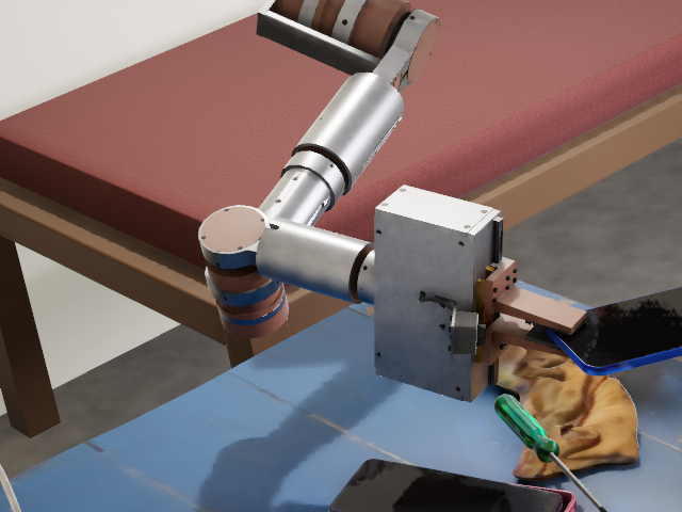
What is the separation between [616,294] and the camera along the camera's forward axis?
335.1 centimetres

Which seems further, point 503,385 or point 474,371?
point 503,385

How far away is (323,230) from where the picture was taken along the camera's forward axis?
154.4 cm

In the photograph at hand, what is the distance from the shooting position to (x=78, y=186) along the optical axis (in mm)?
2860

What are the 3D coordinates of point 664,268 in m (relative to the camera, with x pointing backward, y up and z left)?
(-3.407, -0.021, -0.547)

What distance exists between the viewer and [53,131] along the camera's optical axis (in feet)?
9.78

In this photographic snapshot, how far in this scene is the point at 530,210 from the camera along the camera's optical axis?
109.70 inches

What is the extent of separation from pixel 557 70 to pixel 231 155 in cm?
48.7

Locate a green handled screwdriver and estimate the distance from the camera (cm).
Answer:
(526,422), 154.9 cm

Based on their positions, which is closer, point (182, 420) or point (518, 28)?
point (182, 420)

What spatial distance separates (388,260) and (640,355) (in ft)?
0.66

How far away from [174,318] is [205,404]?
0.98 meters

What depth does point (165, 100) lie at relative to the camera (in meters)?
3.02

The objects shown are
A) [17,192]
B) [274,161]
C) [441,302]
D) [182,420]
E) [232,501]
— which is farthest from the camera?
[17,192]

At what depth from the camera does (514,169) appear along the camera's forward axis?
109.58 inches

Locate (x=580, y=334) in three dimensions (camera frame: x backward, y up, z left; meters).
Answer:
(-1.441, -0.056, -0.171)

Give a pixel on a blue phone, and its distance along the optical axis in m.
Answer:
(603, 328), 1.448 m

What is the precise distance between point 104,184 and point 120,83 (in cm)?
36.6

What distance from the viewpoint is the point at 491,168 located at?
2746 millimetres
